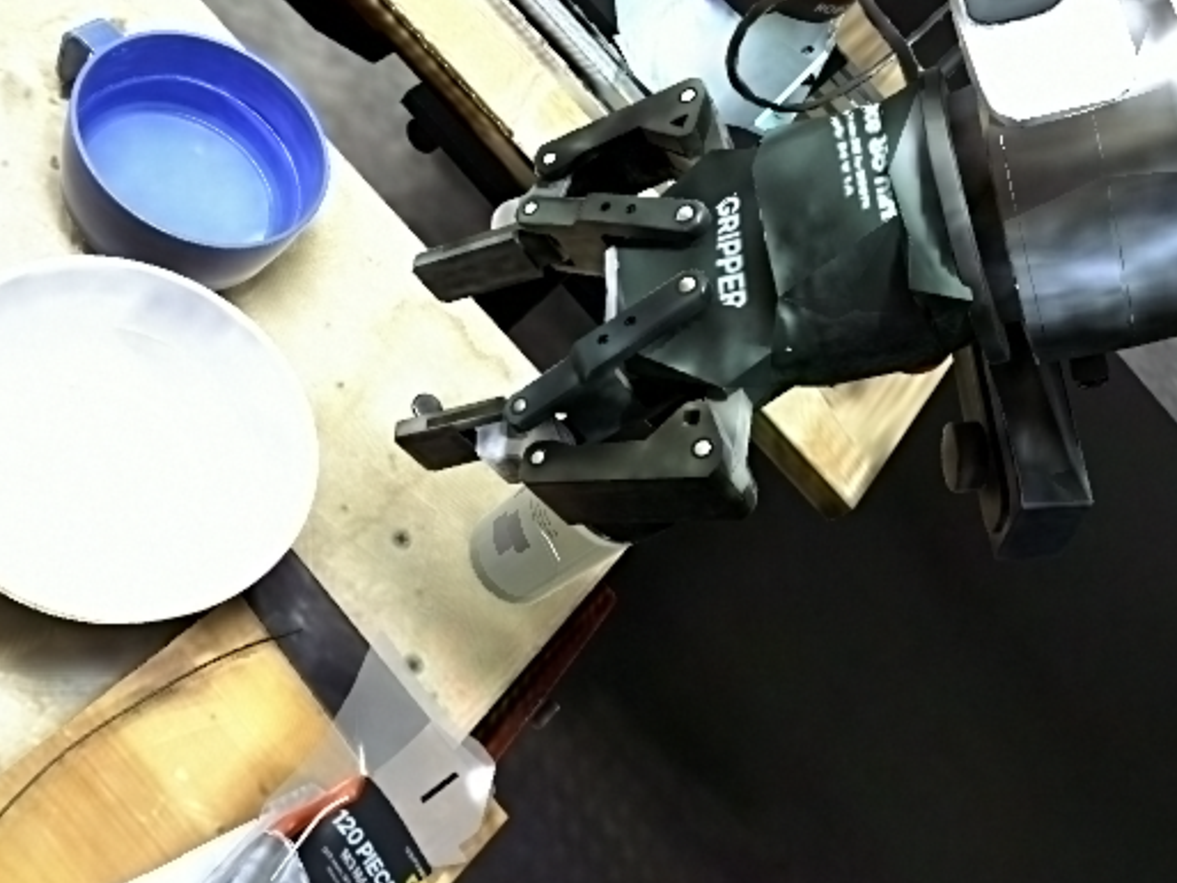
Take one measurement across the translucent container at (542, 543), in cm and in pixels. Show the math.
Real span ≈ 4.5 cm
Opposite edges: (512, 493), (566, 584)
Span in the image = √((566 − 512)² + (584 − 493)²) = 106 px
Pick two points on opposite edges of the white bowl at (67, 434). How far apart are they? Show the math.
Real span ≈ 13.7 cm
Opposite edges: (108, 256), (108, 623)
Span in the image = 623 − 256 = 367 px
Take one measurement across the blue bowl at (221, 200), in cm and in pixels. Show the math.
Real span ≈ 10.9 cm
Opposite edges: (65, 117), (323, 199)
Span in the image = √((323 − 65)² + (199 − 117)²) = 271 px
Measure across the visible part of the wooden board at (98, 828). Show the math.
Real span ≈ 5.5 cm
Opposite edges: (35, 747), (137, 878)
Span in the image = √((137 − 35)² + (878 − 747)²) = 166 px
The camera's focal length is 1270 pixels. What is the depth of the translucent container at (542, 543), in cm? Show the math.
Depth = focal length × real span ÷ span in the image = 1270 × 4.5 ÷ 106 = 53.9 cm
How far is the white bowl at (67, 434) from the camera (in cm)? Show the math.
Depth = focal length × real span ÷ span in the image = 1270 × 13.7 ÷ 367 = 47.4 cm
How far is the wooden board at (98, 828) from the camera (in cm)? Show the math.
Depth = focal length × real span ÷ span in the image = 1270 × 5.5 ÷ 166 = 42.1 cm
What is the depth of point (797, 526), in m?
1.977
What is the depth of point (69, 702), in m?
0.453
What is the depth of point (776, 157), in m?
0.326
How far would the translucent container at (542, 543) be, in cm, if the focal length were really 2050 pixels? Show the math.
Depth = focal length × real span ÷ span in the image = 2050 × 4.5 ÷ 106 = 87.0 cm
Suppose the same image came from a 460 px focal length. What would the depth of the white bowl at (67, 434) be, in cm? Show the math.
Depth = focal length × real span ÷ span in the image = 460 × 13.7 ÷ 367 = 17.2 cm
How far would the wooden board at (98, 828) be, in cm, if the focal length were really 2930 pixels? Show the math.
Depth = focal length × real span ÷ span in the image = 2930 × 5.5 ÷ 166 = 97.1 cm
